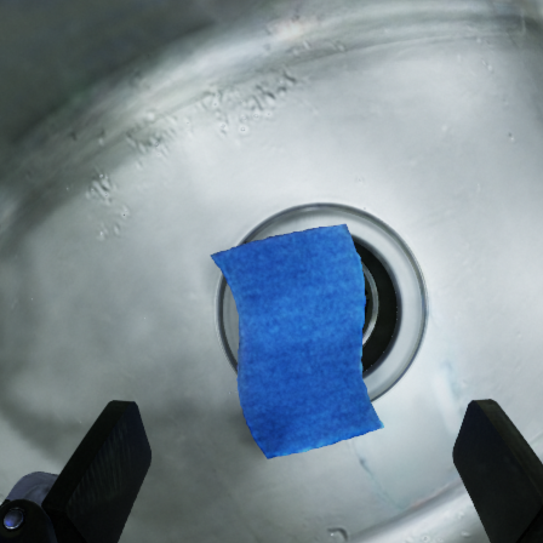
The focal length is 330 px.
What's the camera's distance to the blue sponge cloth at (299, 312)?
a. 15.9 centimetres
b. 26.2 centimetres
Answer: a.
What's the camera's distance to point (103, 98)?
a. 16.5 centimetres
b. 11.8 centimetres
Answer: a.
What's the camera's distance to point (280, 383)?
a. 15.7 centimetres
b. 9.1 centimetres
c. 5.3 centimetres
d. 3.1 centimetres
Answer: a.
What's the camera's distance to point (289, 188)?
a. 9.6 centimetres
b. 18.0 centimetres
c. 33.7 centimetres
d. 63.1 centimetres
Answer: b.
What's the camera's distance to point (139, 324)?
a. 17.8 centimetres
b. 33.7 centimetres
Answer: a.
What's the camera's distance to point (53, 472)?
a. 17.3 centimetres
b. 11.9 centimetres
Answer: a.
